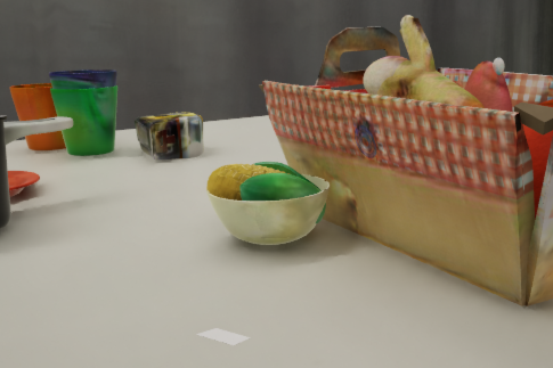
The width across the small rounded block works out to 55 millimeters.
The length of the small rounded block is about 81 millimeters.
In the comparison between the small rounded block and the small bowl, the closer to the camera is the small bowl.
